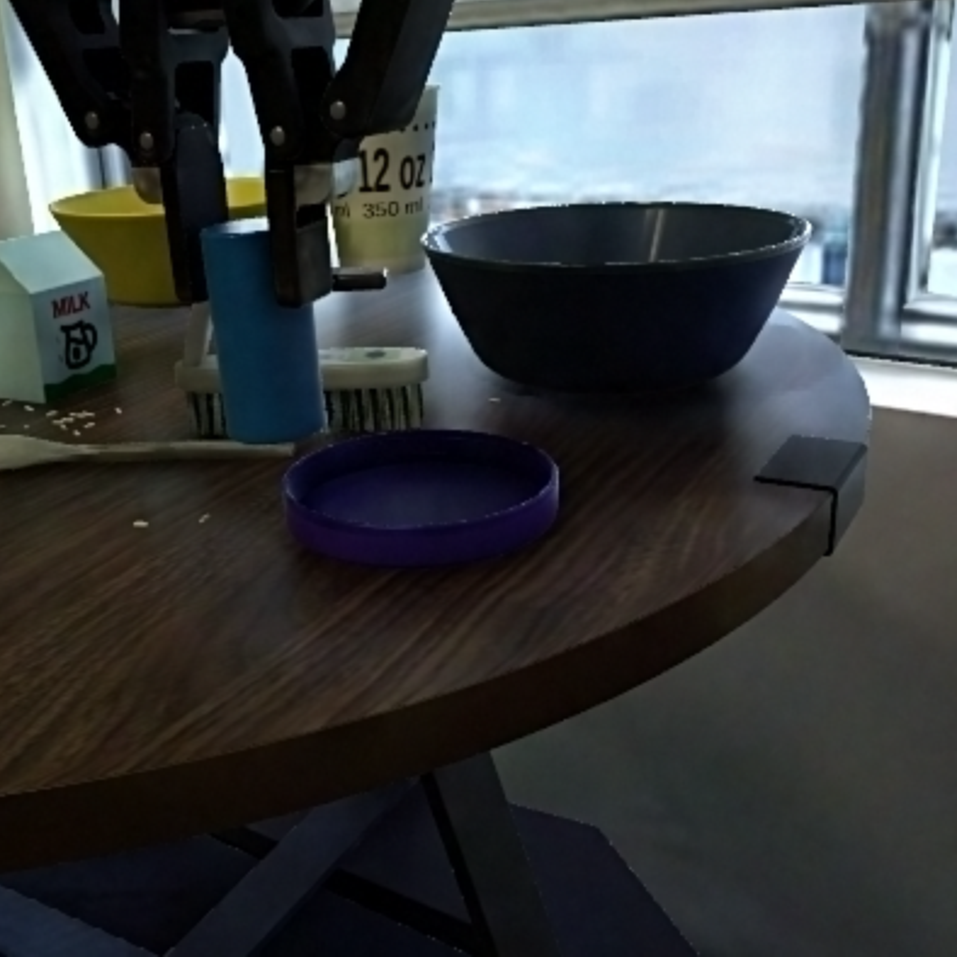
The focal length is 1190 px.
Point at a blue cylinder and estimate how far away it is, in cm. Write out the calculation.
Location: (248, 370)
Edges: (249, 219), (280, 444)
Apparent span = sqrt((280 - 249)^2 + (444 - 219)^2) = 227 px
Actual span ≈ 6.3 cm
Distance = focal length * actual span / apparent span = 1190 * 6.3 / 227 = 33.0 cm
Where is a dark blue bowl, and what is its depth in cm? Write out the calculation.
Location: (579, 297)
Edges: (444, 298), (779, 298)
Apparent span = 779 - 444 = 335 px
Actual span ≈ 14.2 cm
Distance = focal length * actual span / apparent span = 1190 * 14.2 / 335 = 50.4 cm
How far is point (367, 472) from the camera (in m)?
0.45
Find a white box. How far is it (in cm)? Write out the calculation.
Location: (66, 350)
Edges: (21, 237), (50, 401)
Apparent span = sqrt((50 - 21)^2 + (401 - 237)^2) = 167 px
Actual span ≈ 8.1 cm
Distance = focal length * actual span / apparent span = 1190 * 8.1 / 167 = 57.7 cm
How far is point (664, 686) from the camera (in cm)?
136.3
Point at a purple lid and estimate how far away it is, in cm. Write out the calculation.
Location: (418, 516)
Edges: (284, 499), (558, 499)
Apparent span = 558 - 284 = 274 px
Actual span ≈ 9.0 cm
Distance = focal length * actual span / apparent span = 1190 * 9.0 / 274 = 39.1 cm
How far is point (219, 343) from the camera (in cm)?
33.5
